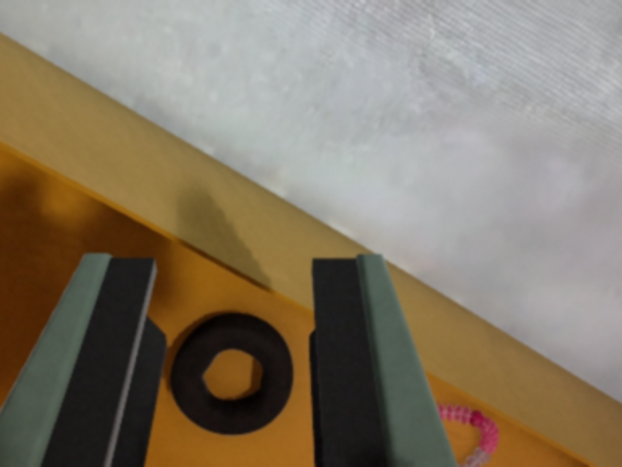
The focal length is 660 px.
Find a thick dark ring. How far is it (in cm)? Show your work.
Pixel: (211, 334)
Opposite edges: (170, 374), (292, 374)
Apparent size = 292 - 170 = 122 px
True size ≈ 4.3 cm
Depth = focal length · true size / apparent size = 660 · 4.3 / 122 = 23.3 cm
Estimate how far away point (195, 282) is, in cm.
22.6
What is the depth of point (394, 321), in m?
0.097
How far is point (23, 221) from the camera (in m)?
0.216
